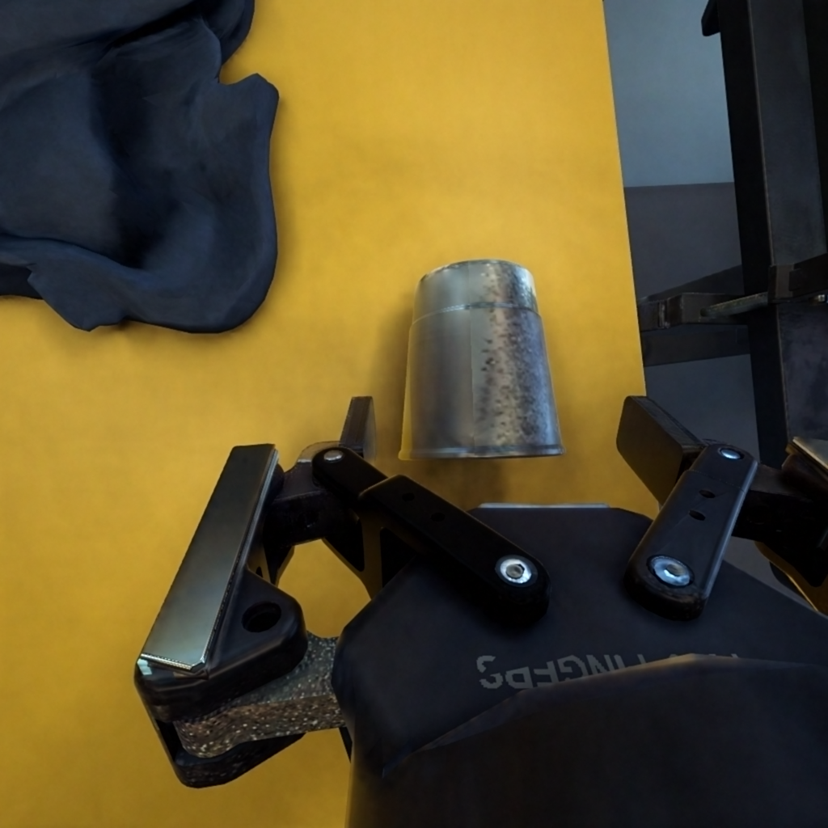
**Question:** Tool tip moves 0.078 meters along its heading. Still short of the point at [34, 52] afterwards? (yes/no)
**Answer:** no

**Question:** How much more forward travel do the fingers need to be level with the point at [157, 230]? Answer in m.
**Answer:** about 0.027 meters

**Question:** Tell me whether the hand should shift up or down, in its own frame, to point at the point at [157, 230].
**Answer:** up

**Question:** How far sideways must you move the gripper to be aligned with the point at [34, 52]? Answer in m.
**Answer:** left 0.165 meters

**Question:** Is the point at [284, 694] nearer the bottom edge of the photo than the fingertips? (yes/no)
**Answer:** yes

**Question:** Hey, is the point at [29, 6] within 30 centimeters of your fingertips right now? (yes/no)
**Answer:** yes

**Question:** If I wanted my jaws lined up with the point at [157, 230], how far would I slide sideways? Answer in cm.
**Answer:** left 12.9 centimeters

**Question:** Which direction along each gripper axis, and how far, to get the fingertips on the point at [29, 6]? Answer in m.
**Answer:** left 0.163 meters, up 0.131 meters, forward 0.042 meters

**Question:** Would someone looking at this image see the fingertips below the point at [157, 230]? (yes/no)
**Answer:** yes

